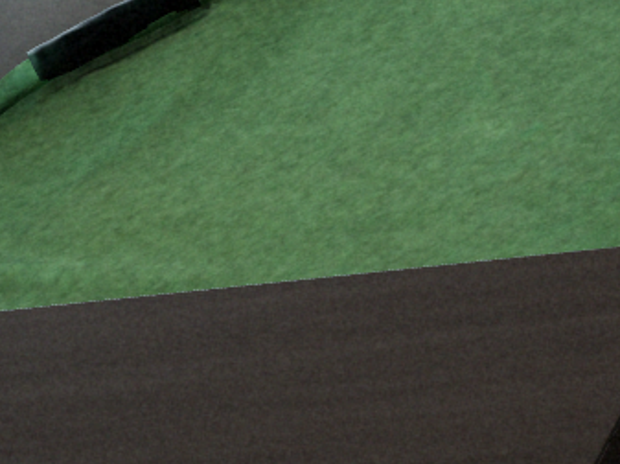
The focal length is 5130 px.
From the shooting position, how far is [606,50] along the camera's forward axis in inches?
52.46

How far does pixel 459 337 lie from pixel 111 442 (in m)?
0.08

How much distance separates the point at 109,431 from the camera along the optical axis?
1.03 metres

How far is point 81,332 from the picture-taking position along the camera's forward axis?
1.07 metres

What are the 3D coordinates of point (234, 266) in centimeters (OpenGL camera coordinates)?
(-1.9, -0.9, -132.5)

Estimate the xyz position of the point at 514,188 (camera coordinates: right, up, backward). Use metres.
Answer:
(0.052, 0.011, -1.295)

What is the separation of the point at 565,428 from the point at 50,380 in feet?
0.46

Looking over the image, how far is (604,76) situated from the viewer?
1.32 m

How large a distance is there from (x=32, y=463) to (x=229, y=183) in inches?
13.28

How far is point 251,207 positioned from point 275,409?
1.120ft

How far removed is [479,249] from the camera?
1.28 m

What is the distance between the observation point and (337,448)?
986 mm

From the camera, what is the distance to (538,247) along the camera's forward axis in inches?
49.84

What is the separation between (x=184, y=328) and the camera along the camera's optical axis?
1.05 meters

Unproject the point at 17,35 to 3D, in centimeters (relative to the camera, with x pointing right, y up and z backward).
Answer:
(-8.5, 5.7, -149.8)

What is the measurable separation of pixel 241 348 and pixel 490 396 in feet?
0.24

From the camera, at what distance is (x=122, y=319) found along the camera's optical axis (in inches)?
41.88
